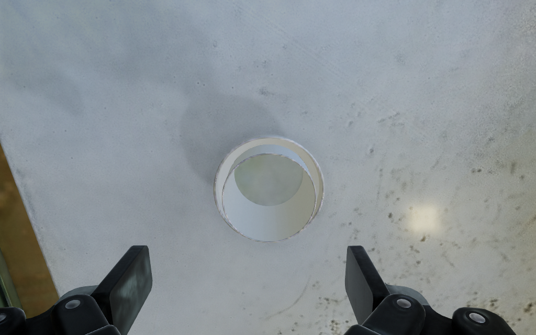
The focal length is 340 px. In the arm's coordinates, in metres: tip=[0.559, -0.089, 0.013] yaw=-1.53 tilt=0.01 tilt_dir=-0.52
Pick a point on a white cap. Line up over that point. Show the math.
White cap: at (258, 193)
Spot straight below the gripper: (256, 184)
Gap right in the image ≈ 0.001 m
Gap up in the image ≈ -0.008 m
Image right, in the arm's axes = (cos(yaw), sin(yaw)) = (cos(-1.53), sin(-1.53)) = (0.041, -0.999)
Image up, in the arm's axes = (-sin(yaw), cos(yaw)) = (0.999, 0.041)
Move = gap right × image right + gap up × image up = 0.001 × (0.041, -0.999) + (-0.008) × (0.999, 0.041) = (-0.008, -0.001) m
Goal = tip + move = (0.559, -0.089) + (-0.008, -0.001) = (0.551, -0.090) m
Distance to move = √((-0.008)² + (-0.001)²) = 0.008 m
Already lined up (within 0.02 m)? 0.008 < 0.02, so yes
